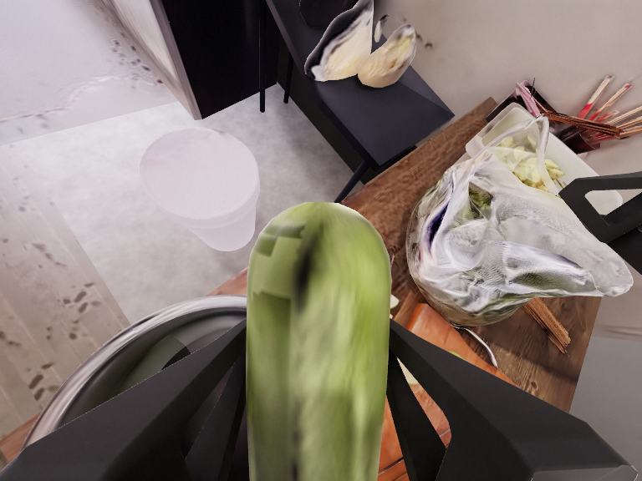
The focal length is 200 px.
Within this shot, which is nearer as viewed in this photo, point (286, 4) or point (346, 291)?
point (346, 291)

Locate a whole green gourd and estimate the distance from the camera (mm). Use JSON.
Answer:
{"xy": [342, 319], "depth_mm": 62}

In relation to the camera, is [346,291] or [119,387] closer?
[346,291]

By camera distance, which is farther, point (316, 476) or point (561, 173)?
point (561, 173)

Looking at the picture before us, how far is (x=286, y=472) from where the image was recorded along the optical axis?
7.0 centimetres

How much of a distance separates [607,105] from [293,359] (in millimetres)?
932

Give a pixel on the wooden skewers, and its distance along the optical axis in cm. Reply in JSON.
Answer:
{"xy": [585, 122], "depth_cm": 50.5}

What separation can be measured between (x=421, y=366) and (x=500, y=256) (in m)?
0.361

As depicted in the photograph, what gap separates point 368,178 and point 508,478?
4.448ft

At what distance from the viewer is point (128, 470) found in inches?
1.40

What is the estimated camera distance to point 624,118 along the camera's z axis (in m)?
0.508

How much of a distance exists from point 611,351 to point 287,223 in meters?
1.521

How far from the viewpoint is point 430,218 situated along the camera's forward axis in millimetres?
323

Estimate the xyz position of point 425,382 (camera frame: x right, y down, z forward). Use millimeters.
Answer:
(31, 43, 61)

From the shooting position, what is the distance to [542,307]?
0.444 meters

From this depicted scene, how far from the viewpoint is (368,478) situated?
78 mm

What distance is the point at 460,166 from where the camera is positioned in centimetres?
34.2

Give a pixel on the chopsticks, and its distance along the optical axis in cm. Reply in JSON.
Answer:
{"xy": [611, 100], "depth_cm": 50.1}

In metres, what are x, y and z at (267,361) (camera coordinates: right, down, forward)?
(-0.018, 0.040, 0.068)

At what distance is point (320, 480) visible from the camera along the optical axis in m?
0.069
